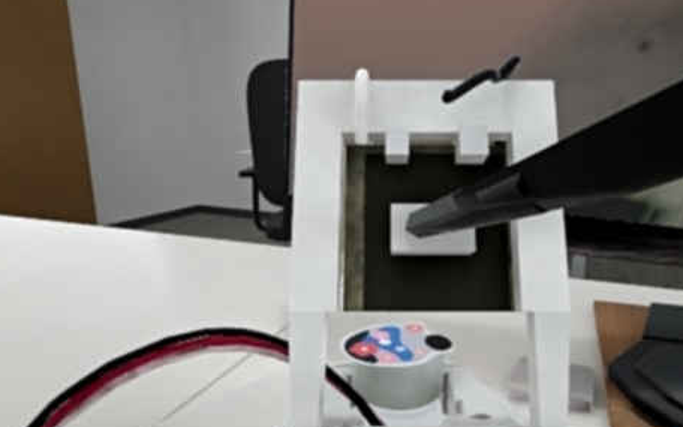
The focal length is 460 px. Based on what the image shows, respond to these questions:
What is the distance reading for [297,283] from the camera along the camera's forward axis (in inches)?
3.10

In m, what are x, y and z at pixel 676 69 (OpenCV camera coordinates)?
(0.204, -0.087, 0.260)

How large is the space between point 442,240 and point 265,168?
174.8cm

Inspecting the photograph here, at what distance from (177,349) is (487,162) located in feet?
0.238

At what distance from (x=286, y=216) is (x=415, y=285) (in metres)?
0.296

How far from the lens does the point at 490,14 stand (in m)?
0.303

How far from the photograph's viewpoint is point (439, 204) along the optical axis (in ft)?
0.203

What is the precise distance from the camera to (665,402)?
0.896ft

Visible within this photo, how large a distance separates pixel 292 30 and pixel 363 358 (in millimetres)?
295

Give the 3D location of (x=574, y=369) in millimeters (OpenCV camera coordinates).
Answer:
(178, 118, 334)

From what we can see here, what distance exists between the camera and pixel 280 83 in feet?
5.479

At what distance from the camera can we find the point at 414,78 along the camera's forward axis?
1.071 ft

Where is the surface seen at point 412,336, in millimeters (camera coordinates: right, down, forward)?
(24, 40, 151)

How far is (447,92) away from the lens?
69 millimetres

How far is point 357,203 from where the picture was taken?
0.085 meters

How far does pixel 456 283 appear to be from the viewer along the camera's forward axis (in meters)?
0.080

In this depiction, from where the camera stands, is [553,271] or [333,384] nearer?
[553,271]

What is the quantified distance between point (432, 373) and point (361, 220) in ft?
0.250
